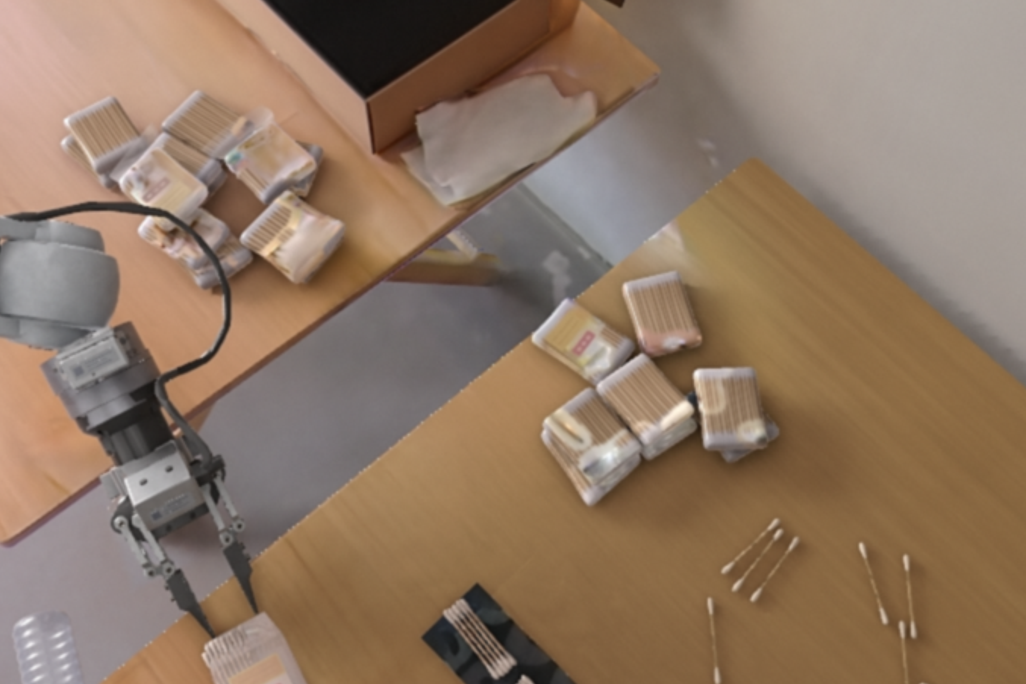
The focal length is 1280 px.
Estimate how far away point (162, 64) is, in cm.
128.3
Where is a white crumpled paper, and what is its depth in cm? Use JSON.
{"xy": [453, 161], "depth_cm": 122.6}
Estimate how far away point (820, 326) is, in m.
1.17
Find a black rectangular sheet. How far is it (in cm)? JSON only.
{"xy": [488, 614], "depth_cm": 102.5}
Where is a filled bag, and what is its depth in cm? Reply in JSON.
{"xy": [287, 219], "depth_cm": 116.4}
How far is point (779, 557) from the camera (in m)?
1.06
